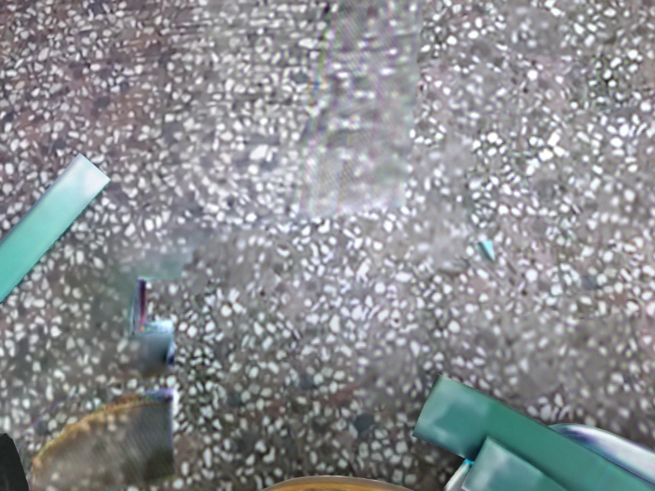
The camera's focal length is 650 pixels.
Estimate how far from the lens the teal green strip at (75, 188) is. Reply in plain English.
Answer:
9.5 in from the camera.
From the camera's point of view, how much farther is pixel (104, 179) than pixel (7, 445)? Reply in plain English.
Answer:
by 5.7 in
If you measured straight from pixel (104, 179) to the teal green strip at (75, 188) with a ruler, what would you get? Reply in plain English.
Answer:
~0.4 in
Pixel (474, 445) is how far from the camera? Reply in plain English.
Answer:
The depth is 7.4 in.
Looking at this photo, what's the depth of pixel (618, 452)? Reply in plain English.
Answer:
Approximately 7.4 in.
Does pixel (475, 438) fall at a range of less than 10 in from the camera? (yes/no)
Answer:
yes
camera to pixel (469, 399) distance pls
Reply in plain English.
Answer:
That's 7.5 in.
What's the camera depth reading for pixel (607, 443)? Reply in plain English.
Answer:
It's 7.4 in away.
